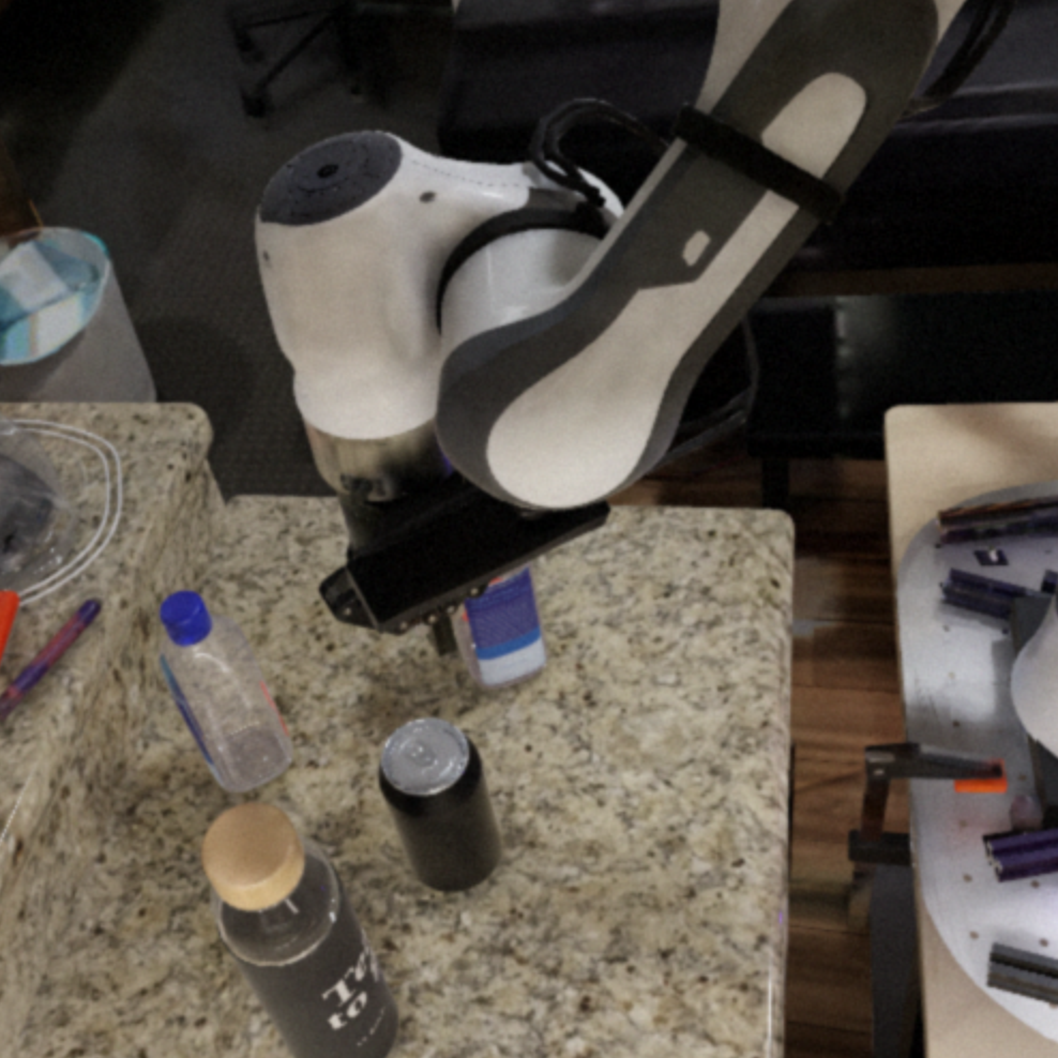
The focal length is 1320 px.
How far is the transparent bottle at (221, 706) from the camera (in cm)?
89.5
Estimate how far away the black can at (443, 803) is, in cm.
83.6
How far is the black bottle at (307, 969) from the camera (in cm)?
71.7
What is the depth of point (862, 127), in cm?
47.5
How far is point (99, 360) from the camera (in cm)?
256.7
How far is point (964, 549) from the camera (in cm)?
104.1
